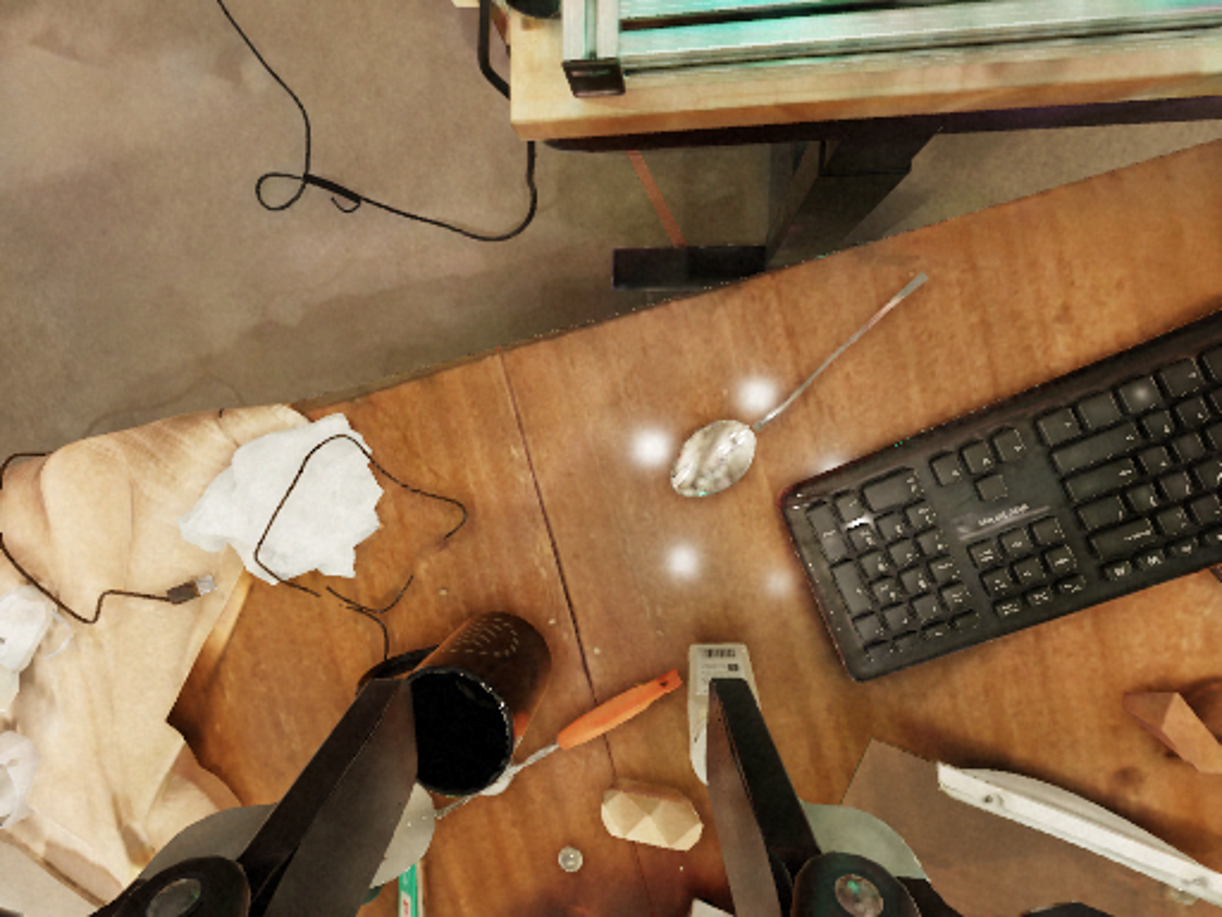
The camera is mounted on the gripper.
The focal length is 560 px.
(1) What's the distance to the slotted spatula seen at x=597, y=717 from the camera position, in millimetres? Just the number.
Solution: 412
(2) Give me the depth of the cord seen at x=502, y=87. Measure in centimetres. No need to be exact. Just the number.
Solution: 44
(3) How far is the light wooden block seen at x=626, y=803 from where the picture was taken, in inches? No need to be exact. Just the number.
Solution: 16
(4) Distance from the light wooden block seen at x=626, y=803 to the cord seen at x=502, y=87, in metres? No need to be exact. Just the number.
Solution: 0.55
